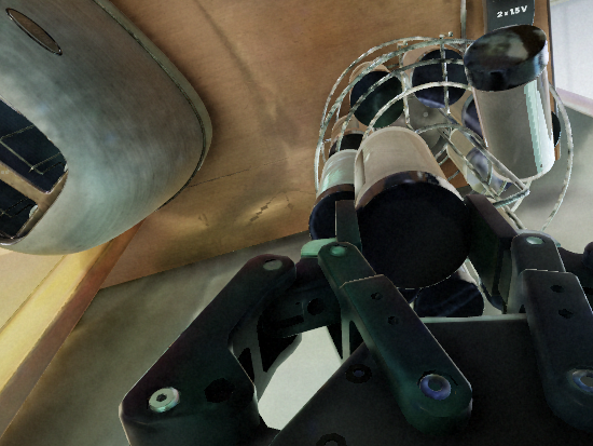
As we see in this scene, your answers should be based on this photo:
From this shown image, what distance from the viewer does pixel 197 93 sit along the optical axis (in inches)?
18.07

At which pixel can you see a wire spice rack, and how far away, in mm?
(415, 116), 446 mm

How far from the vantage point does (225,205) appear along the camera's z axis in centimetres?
51.5

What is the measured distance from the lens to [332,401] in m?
0.079

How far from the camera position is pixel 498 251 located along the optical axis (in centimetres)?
12.9

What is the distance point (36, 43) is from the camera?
301 millimetres

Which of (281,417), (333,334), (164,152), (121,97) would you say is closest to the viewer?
(333,334)

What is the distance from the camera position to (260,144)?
0.479 metres

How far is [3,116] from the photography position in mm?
346

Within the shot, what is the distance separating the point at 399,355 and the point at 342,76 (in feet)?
1.157

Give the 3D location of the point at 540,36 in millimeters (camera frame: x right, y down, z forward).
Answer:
(134, -101, 226)

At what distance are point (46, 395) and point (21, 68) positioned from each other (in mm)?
314

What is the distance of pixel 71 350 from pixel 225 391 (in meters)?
0.495

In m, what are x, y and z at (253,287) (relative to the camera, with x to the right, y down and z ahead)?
(-0.010, 0.016, 0.110)

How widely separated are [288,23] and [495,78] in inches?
9.91

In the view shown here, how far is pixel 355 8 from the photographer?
0.412 m

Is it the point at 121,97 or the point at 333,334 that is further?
the point at 121,97
